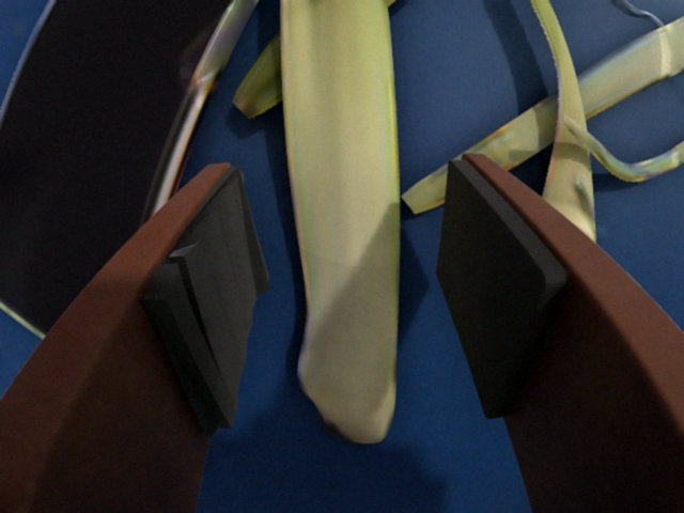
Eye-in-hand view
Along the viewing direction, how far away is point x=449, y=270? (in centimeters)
I'd estimate 6.3 cm.
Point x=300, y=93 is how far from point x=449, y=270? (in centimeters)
About 4.7 cm apart.
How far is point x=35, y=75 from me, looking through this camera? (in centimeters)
6.9 cm or so.
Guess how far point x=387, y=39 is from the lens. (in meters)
0.067 m or so.
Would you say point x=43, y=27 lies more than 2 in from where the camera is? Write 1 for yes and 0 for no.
1
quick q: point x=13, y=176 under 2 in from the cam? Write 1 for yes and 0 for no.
0
